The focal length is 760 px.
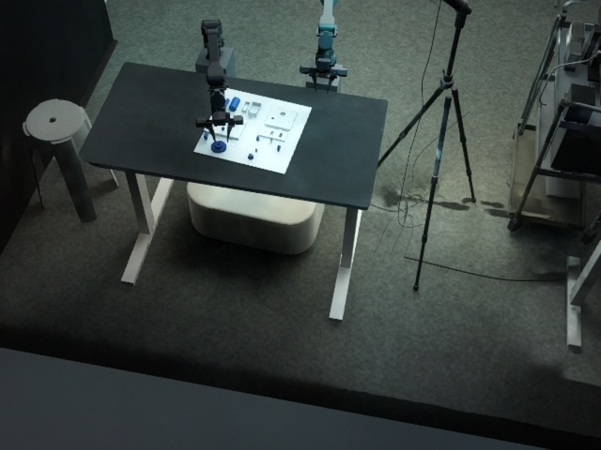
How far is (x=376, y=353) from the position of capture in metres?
3.512

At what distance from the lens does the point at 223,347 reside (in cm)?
351.7

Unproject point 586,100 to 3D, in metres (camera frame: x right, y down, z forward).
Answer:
(1.196, -0.520, 3.193)

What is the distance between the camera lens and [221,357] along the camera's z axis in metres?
3.486

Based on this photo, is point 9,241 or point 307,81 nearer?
point 307,81

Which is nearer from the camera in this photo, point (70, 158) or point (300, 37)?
point (70, 158)

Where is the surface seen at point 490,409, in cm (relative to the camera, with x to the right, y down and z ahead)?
(83.8, 81.3, 336.3)

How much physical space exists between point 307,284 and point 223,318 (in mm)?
444

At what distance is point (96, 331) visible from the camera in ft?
11.657

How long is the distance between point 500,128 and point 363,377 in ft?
5.808

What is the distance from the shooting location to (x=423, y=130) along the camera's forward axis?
14.262 ft

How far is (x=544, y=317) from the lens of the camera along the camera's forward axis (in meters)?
3.642

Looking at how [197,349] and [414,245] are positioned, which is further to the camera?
[414,245]

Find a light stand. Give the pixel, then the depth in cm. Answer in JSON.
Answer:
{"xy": [445, 80], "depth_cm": 313.8}

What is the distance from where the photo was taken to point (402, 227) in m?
3.932

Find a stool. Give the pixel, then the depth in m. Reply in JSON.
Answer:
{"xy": [68, 125], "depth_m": 3.564}

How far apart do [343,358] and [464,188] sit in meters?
1.219

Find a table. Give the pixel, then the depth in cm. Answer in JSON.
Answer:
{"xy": [577, 293], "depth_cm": 356.7}

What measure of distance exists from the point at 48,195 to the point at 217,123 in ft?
4.941

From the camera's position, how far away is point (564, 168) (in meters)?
3.561
